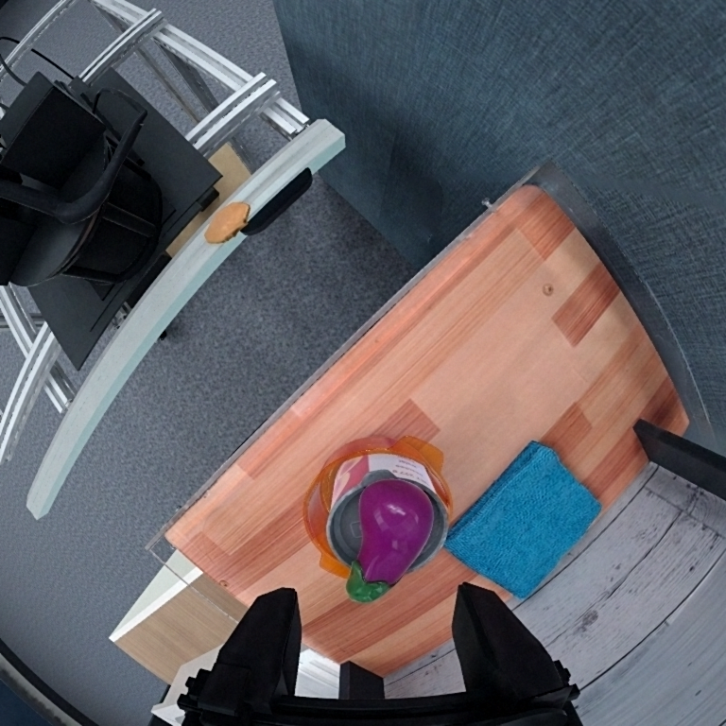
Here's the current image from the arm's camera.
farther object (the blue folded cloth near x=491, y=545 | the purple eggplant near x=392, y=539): The blue folded cloth.
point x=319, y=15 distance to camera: 0.23 meters.
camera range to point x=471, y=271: 0.22 meters.
